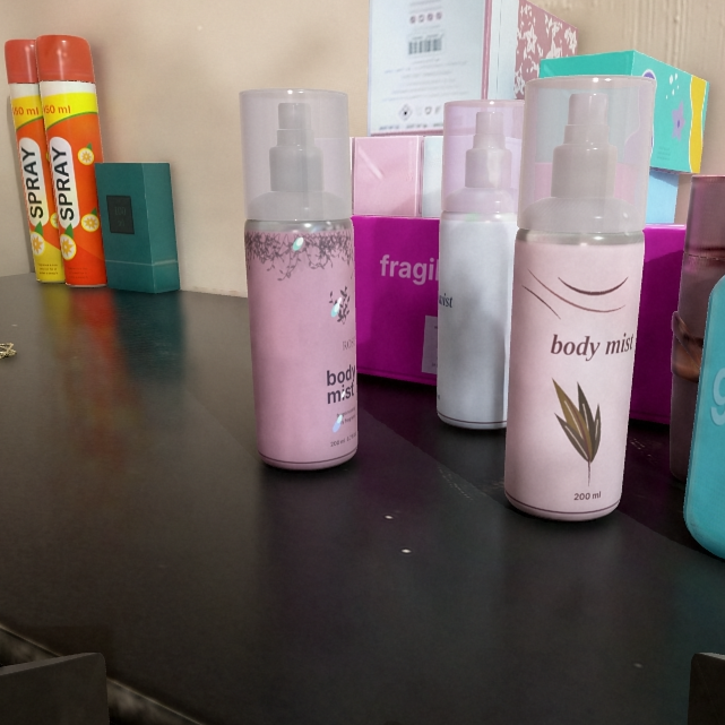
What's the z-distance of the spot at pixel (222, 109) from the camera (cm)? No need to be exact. 86
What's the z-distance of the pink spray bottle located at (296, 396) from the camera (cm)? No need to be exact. 37
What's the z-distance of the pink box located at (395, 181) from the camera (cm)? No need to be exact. 53
